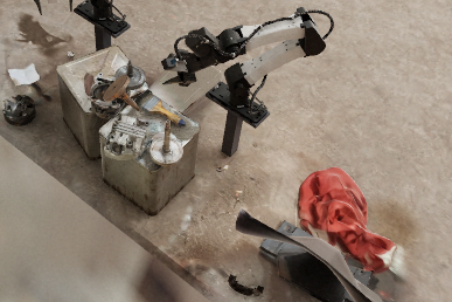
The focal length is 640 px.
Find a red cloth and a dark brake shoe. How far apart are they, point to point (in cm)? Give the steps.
Red cloth: at (339, 215), depth ≈ 210.5 cm
Dark brake shoe: at (242, 288), depth ≈ 197.3 cm
Offset across the image ≈ 39.2 cm
Depth offset = 210.5 - 197.3 = 13.2 cm
Distance = √(offset across the image² + depth offset²) = √(39.2² + 13.2²) = 41.4 cm
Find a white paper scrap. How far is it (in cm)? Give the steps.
Location: (21, 77)
Edge pixels: (11, 78), (37, 71)
Apparent size = √((37 - 11)² + (78 - 71)²) = 27 px
Real size ≈ 10.1 cm
Distance = focal length · real size / apparent size = 640 · 10.1 / 27 = 239.4 cm
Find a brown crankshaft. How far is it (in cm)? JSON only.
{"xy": [111, 91], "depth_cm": 195.3}
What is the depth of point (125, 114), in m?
2.05
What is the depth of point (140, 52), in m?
2.60
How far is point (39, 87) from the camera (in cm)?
244.8
